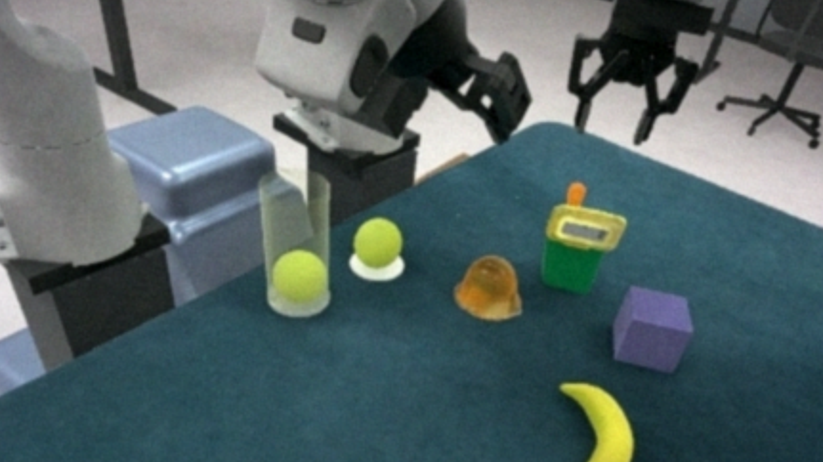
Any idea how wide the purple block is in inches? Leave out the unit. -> 3.8
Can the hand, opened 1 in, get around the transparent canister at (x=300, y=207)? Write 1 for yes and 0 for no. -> 0
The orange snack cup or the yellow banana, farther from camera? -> orange snack cup
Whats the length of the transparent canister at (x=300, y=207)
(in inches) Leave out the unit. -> 6.7
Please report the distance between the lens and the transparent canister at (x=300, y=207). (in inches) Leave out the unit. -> 24.5
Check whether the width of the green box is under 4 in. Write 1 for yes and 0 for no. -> 1
